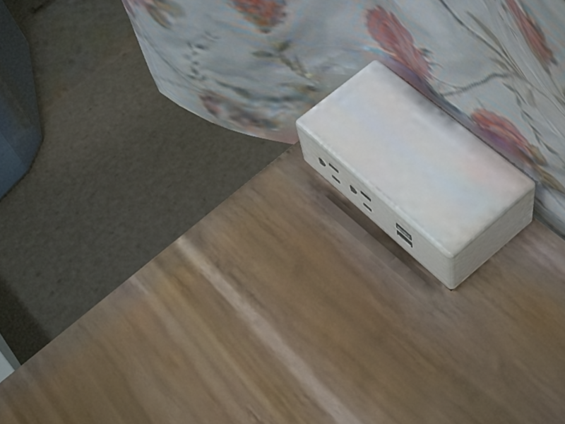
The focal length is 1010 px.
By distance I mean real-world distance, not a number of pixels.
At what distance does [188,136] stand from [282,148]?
6.92 inches

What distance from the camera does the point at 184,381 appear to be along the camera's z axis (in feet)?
2.012

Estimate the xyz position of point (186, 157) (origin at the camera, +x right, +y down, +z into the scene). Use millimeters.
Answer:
(-170, -97, 1786)

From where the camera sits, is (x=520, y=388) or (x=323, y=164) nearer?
(x=520, y=388)

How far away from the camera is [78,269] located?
1.707 meters

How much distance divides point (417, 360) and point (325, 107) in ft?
0.553

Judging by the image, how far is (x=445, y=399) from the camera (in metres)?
0.578

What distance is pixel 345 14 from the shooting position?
2.088 ft

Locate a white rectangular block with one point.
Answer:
[456,208]

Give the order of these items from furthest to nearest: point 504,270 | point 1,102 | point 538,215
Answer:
point 1,102
point 538,215
point 504,270

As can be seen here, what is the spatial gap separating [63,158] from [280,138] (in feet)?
3.733

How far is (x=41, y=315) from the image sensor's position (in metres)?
1.674

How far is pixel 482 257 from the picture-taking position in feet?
1.979

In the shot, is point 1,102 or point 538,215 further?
point 1,102

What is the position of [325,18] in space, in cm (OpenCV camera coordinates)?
(2.8, -12.3, 64.2)

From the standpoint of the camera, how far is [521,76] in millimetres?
506

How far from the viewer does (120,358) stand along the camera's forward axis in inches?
24.78

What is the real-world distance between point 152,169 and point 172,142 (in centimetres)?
6.4
